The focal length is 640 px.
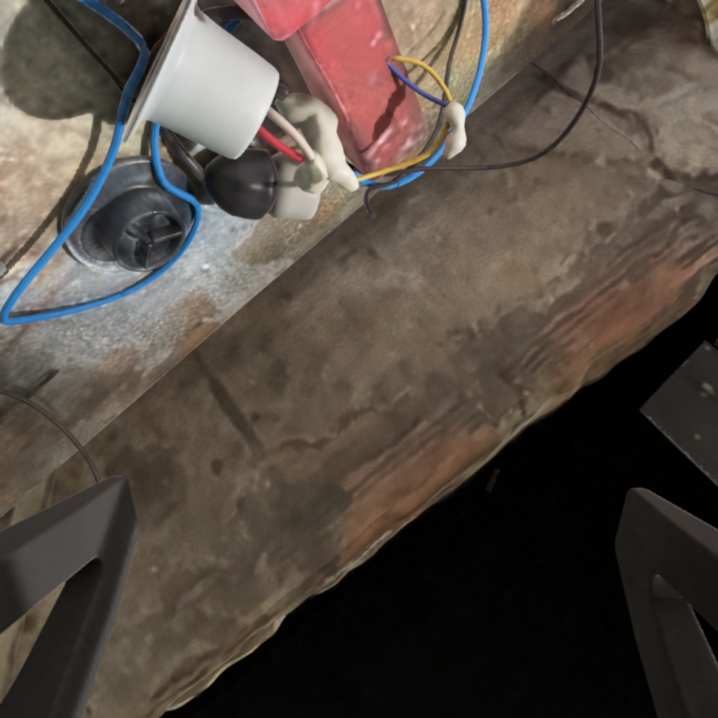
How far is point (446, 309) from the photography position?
44.9 cm

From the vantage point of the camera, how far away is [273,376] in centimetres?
46.3

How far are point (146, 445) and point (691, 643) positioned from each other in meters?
0.434

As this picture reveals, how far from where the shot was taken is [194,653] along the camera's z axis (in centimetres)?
43.4

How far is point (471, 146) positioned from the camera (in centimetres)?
48.0

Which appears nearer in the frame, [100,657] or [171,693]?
[100,657]

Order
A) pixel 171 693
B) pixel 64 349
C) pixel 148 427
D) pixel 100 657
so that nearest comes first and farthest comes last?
pixel 100 657
pixel 64 349
pixel 171 693
pixel 148 427

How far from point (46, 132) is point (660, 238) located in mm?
378

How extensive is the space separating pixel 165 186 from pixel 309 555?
0.260 m

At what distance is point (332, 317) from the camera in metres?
0.466

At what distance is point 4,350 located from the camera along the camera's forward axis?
1.092ft

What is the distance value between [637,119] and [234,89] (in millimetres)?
335

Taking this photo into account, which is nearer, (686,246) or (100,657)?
(100,657)

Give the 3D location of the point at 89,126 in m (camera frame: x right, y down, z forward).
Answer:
(-0.115, -0.099, 0.272)

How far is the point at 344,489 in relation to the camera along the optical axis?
441 millimetres

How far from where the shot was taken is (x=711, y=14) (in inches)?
16.97

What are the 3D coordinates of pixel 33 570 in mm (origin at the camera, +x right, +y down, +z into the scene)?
(-44, 29, 86)
